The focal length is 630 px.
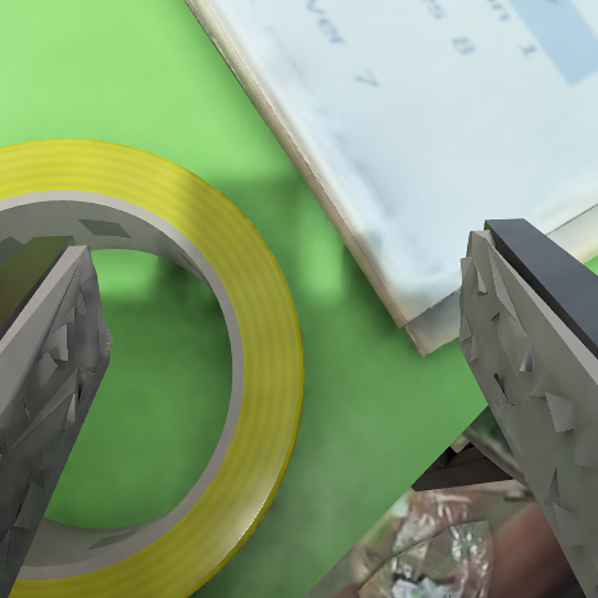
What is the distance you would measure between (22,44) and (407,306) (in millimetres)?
144

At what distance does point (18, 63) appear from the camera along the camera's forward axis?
0.638 feet

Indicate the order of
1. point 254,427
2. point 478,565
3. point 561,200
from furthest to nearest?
point 478,565 → point 561,200 → point 254,427

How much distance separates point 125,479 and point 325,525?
2.22 inches

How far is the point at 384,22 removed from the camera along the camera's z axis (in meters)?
0.176

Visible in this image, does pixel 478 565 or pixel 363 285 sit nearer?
pixel 363 285

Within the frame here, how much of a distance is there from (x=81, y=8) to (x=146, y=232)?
0.092 metres

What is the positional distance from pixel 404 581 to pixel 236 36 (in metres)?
0.808

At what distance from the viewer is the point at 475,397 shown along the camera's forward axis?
178mm

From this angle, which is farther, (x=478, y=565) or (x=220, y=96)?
(x=478, y=565)

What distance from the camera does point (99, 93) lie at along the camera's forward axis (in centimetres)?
19.3

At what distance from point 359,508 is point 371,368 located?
0.038m

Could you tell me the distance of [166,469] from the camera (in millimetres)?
173

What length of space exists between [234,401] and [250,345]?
0.040ft

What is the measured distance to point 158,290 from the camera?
0.597 feet

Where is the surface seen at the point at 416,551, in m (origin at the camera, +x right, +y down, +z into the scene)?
(0.157, 0.337, 0.840)

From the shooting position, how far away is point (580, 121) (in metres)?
0.172

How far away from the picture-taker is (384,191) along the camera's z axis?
16.7cm

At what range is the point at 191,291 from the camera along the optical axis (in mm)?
182

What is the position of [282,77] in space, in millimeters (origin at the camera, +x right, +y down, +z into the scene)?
(-4, -61, 172)

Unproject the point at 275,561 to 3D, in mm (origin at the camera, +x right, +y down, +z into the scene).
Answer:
(-6, 71, 170)

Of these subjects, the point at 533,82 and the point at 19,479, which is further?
the point at 533,82

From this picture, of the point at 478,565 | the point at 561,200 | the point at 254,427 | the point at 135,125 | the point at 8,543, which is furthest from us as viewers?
the point at 478,565
